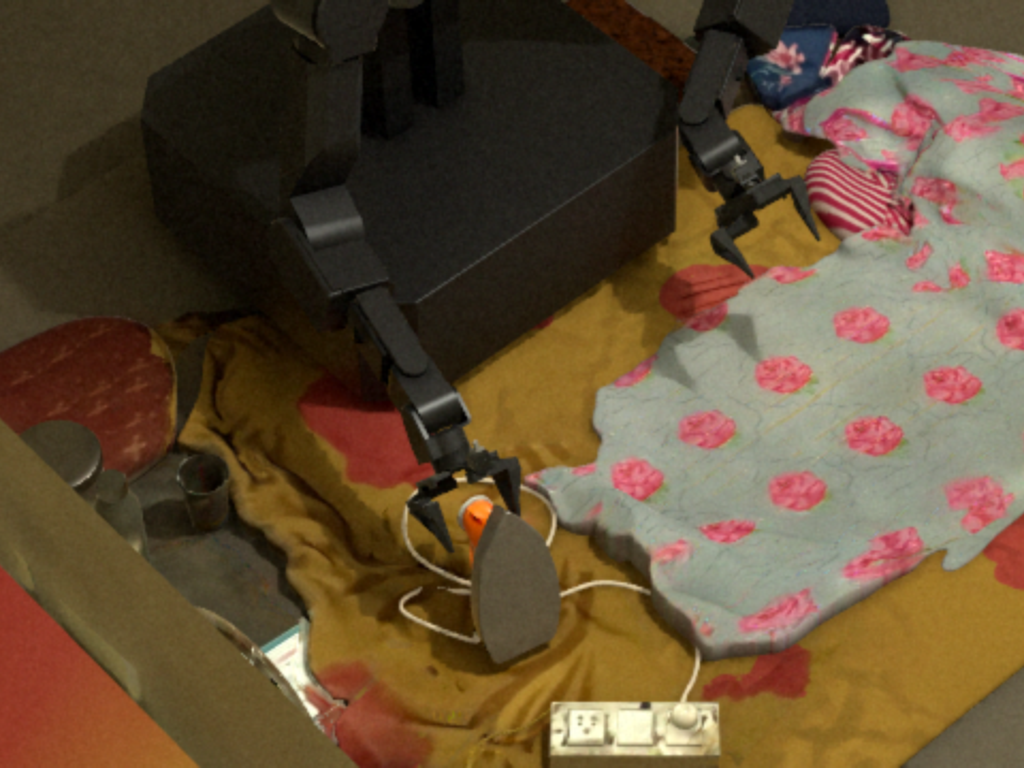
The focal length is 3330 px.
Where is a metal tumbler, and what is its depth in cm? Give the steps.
Pixel: (201, 493)
Edge pixels: (203, 454), (203, 531)
Size in pixels = 531 - 454 = 77 px
Physical size ~ 10.7 cm
Distance = focal length * physical size / size in pixels = 3330 * 10.7 / 77 = 462.7 cm
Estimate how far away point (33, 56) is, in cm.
522.8
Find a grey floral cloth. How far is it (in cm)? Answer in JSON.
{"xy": [754, 468], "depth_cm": 461.2}
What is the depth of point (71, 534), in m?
4.239
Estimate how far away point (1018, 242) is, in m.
4.816
